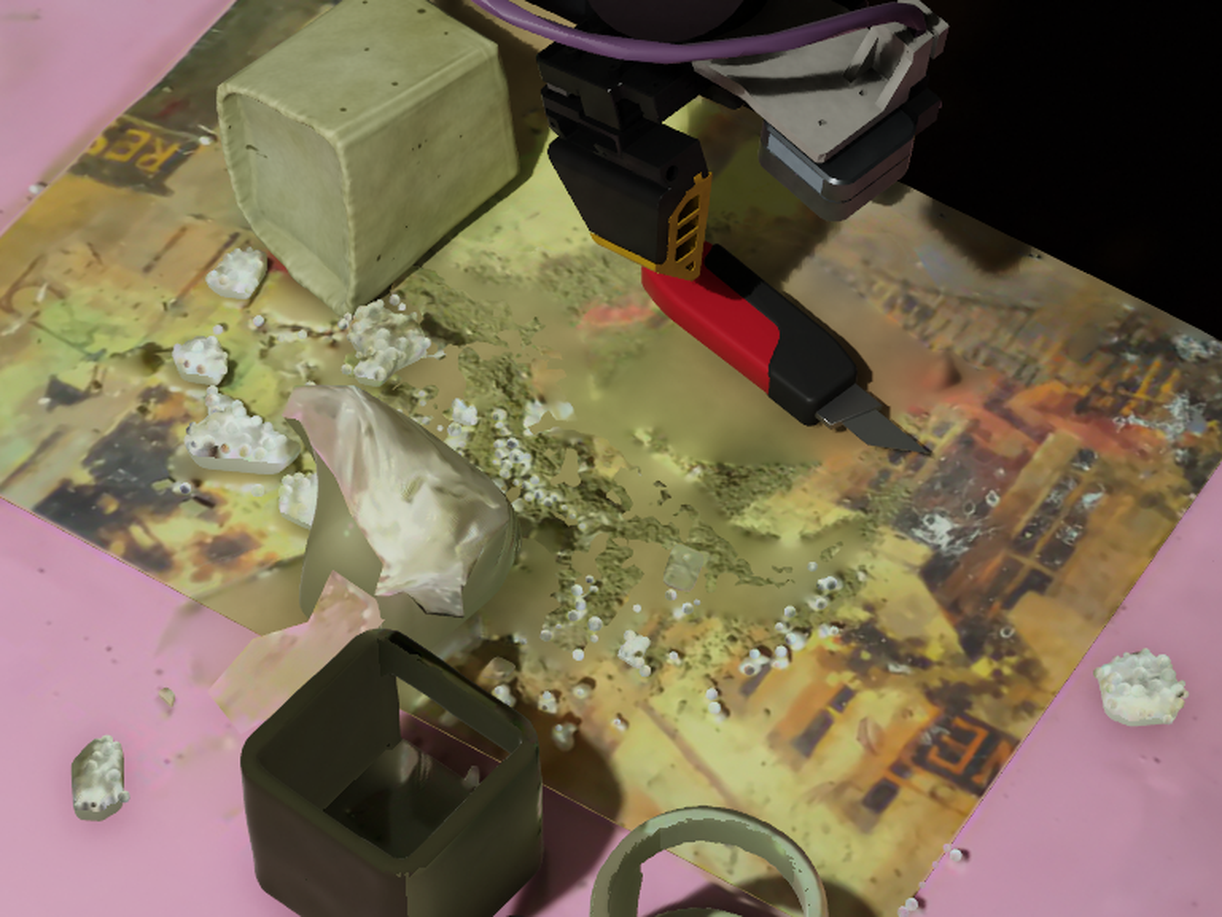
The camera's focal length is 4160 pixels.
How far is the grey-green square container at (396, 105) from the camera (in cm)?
165.0
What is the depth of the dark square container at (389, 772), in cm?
138.7
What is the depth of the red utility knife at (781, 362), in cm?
157.8
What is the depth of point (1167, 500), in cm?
154.2
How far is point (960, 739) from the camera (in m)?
1.475
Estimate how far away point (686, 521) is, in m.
1.534
